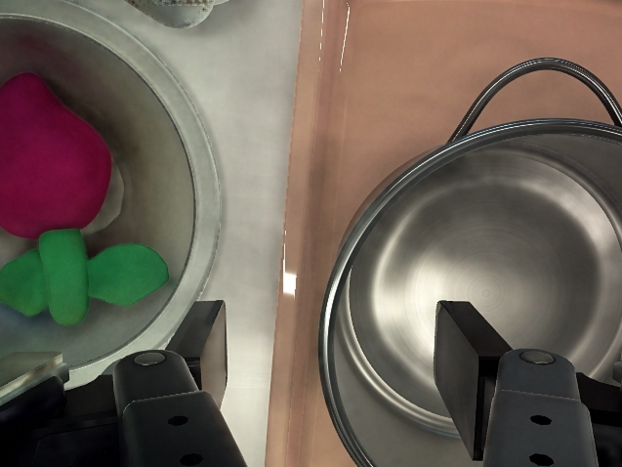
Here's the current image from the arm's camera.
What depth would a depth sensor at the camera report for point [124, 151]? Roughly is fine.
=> 12 inches
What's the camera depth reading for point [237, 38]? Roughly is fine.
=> 9 inches
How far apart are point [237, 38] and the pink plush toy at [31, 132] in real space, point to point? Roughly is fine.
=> 4 inches
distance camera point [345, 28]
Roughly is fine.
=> 8 inches
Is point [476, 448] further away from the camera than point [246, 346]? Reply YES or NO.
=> NO
